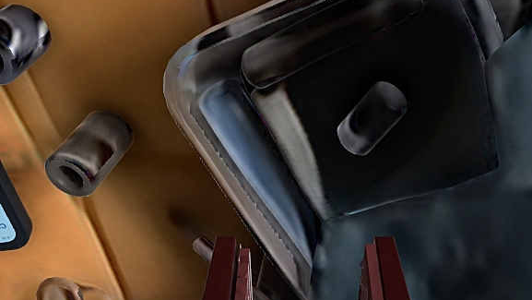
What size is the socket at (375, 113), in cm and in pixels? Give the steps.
Physical size ≈ 2.4 cm
Edges: (345, 147), (398, 89)
Apparent size = √((398 − 345)² + (147 − 89)²) = 79 px
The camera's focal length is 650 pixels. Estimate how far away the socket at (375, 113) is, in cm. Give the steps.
Distance from the camera = focal length × physical size ÷ apparent size = 650 × 2.4 ÷ 79 = 19.7 cm
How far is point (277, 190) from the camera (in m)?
0.232
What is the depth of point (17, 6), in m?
0.251
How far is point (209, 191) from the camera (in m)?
0.290
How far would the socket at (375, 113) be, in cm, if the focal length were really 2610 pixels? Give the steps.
Distance from the camera = focal length × physical size ÷ apparent size = 2610 × 2.4 ÷ 79 = 79.3 cm
